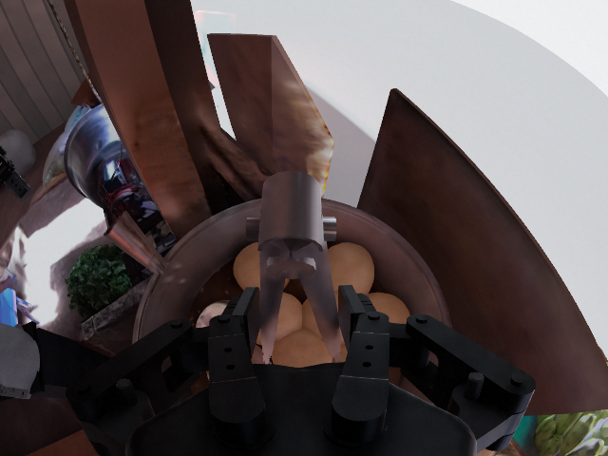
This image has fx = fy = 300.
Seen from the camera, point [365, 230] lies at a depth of 40 centimetres.
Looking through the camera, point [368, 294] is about 37 centimetres away.
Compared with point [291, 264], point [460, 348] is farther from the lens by 3 centimetres.
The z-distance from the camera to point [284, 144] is 38 centimetres.
